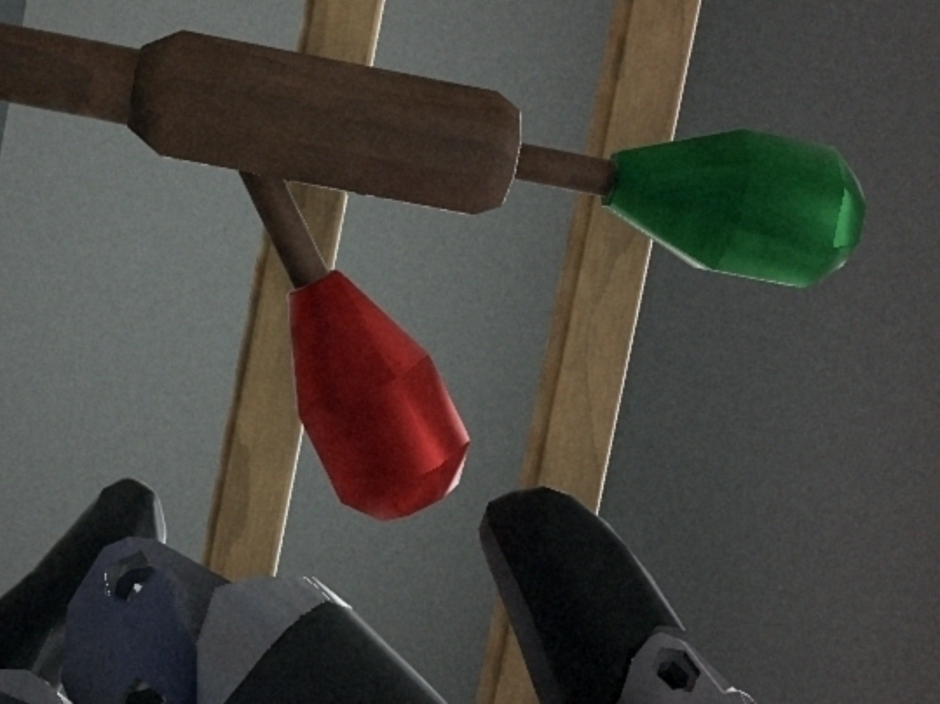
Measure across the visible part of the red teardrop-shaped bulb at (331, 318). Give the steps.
Real size ≈ 3.8 cm
Edges: (263, 176), (423, 508)
Size in the image = √((423 − 263)² + (508 − 176)²) = 369 px
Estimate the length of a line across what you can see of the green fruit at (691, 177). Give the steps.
Real size ≈ 1.3 cm
Edges: (677, 255), (700, 135)
Size in the image = √((700 − 677)² + (255 − 135)²) = 122 px
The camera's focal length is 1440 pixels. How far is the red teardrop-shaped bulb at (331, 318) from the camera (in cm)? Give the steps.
Depth = focal length × real size / size in the image = 1440 × 3.8 / 369 = 14.8 cm
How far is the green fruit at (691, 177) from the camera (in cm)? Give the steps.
Depth = focal length × real size / size in the image = 1440 × 1.3 / 122 = 15.3 cm
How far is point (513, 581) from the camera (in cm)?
14.3
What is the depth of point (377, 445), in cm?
14.6
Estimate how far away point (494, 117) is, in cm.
14.6
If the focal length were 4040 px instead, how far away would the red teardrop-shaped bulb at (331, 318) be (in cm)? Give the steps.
Depth = focal length × real size / size in the image = 4040 × 3.8 / 369 = 41.6 cm
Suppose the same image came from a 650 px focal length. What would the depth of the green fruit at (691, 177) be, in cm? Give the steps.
Depth = focal length × real size / size in the image = 650 × 1.3 / 122 = 6.9 cm
